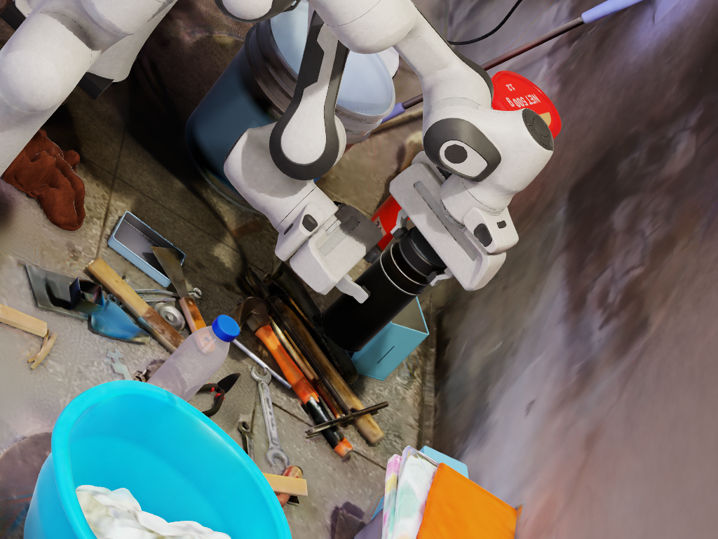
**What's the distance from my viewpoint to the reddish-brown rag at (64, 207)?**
4.20m.

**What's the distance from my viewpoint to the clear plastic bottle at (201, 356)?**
3.99m.

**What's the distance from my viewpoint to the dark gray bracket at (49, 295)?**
4.08m.

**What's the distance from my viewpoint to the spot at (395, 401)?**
4.46m.

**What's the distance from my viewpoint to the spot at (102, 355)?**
4.07m.

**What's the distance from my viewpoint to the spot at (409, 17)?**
3.77m.

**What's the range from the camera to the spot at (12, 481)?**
3.77m.

